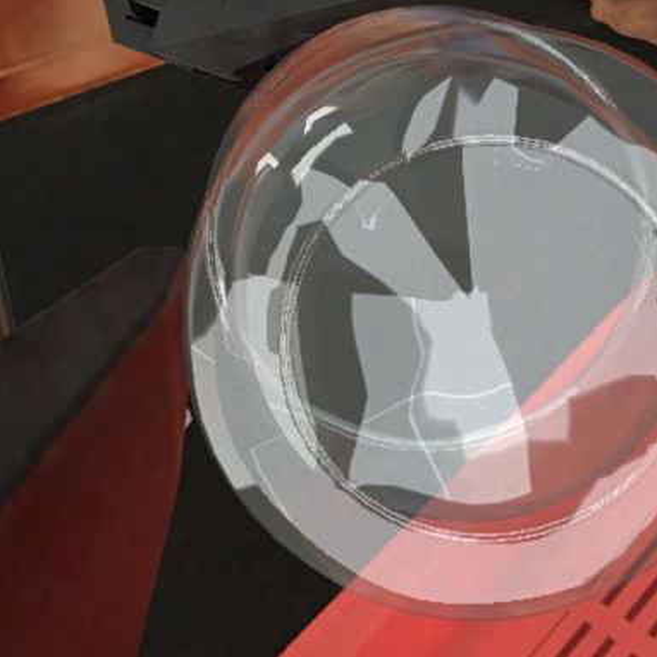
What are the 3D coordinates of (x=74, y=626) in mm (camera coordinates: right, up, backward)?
(-16, -19, -79)

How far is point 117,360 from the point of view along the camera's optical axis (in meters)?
0.084

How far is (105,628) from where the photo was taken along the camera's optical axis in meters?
0.086

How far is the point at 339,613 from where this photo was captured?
256 millimetres

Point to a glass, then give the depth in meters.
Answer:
(437, 408), 0.096 meters

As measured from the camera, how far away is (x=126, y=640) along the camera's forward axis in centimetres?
9.2

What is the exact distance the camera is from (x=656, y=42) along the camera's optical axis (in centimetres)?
45.6

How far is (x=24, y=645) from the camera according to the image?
7.1cm

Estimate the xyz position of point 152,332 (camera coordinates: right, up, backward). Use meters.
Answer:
(-0.013, 0.000, -0.092)

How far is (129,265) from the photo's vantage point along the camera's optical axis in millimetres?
103

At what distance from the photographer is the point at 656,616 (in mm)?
264
